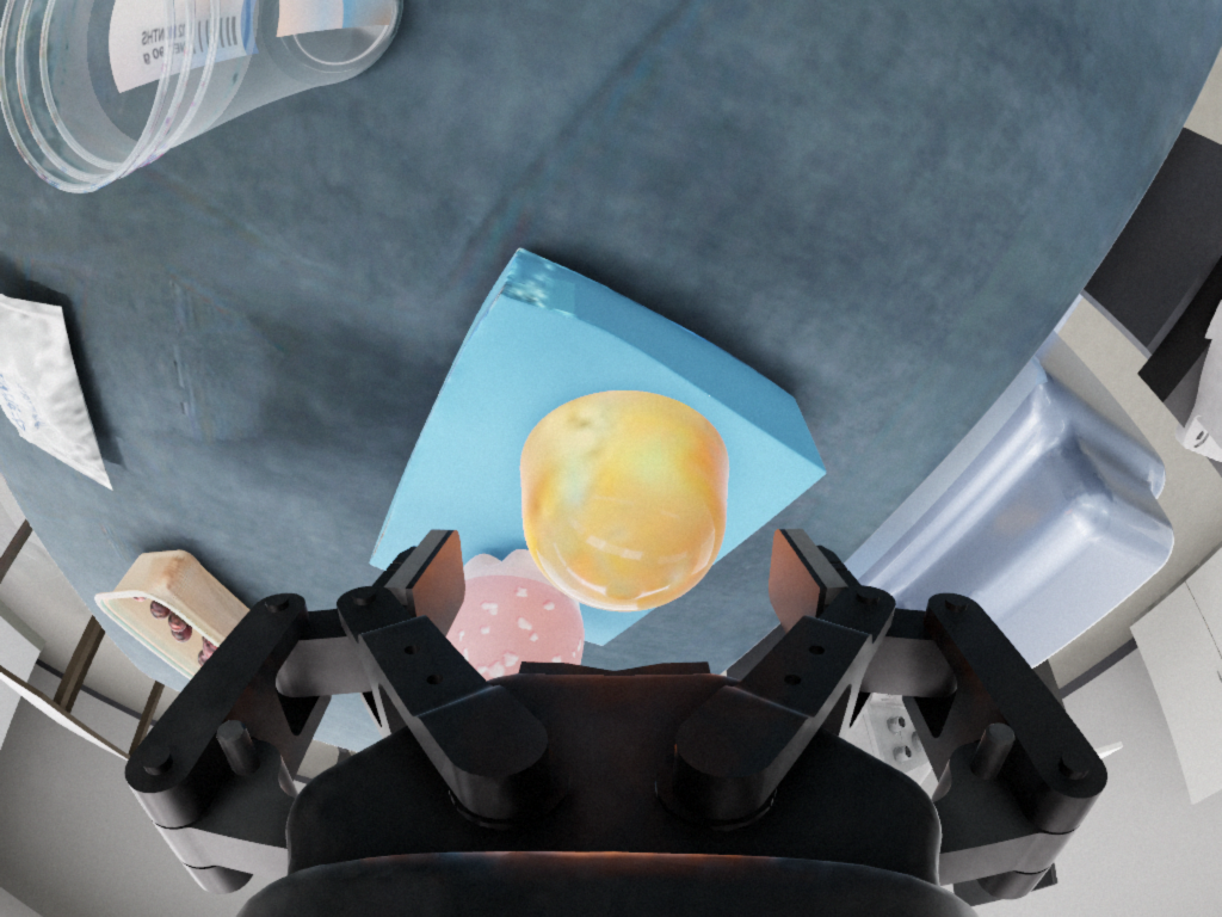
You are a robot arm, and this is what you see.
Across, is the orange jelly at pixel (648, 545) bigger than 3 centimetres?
yes
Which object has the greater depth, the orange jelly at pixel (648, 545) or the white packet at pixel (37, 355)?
the white packet
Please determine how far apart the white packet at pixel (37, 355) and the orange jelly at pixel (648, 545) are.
around 34.8 centimetres
